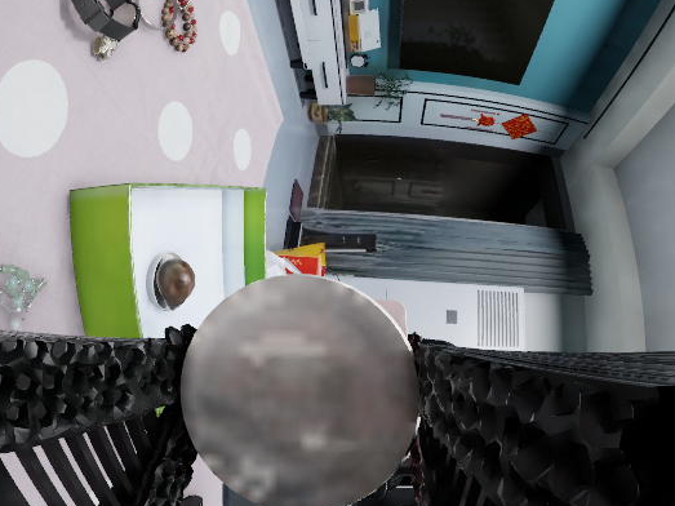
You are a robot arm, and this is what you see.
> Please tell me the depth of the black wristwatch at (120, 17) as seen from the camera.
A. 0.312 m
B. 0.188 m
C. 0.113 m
B.
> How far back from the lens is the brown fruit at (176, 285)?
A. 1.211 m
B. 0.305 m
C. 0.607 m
B.
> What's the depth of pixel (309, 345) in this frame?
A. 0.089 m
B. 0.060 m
B.
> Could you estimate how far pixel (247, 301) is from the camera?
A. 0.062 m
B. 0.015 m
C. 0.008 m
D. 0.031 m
A.
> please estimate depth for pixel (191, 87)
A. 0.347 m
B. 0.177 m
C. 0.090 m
A.
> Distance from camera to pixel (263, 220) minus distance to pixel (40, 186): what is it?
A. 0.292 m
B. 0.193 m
A.
